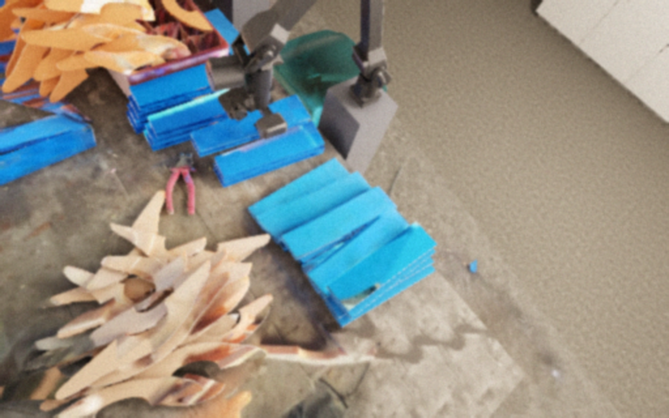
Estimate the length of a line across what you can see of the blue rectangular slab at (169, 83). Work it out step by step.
True size ≈ 7.2 cm
Edges: (167, 74), (175, 100)
Apparent size = √((175 - 167)² + (100 - 74)²) = 27 px
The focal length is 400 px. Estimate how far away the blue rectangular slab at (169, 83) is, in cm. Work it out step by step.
Depth = focal length · true size / apparent size = 400 · 7.2 / 27 = 106.7 cm
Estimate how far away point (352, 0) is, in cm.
255.2
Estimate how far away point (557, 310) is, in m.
1.788
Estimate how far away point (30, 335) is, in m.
0.760
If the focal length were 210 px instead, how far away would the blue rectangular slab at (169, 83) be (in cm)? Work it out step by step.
Depth = focal length · true size / apparent size = 210 · 7.2 / 27 = 56.0 cm
